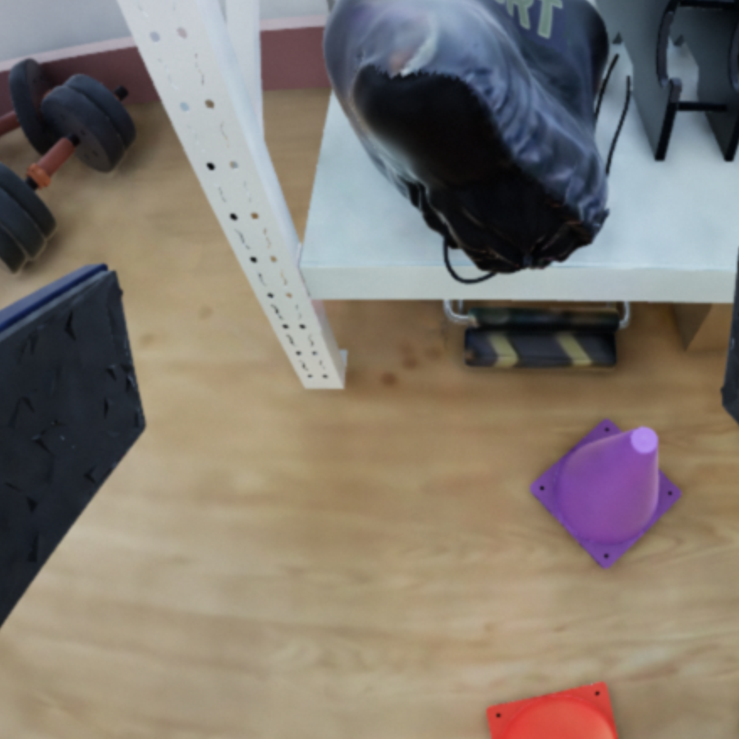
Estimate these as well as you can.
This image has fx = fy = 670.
What is the forward (approach-axis) distance from the jaw tips to the black drawstring bag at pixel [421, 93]? Answer: Still 32.8 centimetres.
what sideways move puts the gripper in line with the black drawstring bag? Answer: It comes to 0.3 centimetres left.
Which direction, left or right, aligns the end effector with the spot at pixel [500, 100]? Answer: Right, I think.
In the end effector frame, what up/down move lines me up with the spot at pixel [138, 14]? Answer: Nudge it 9.6 centimetres up.
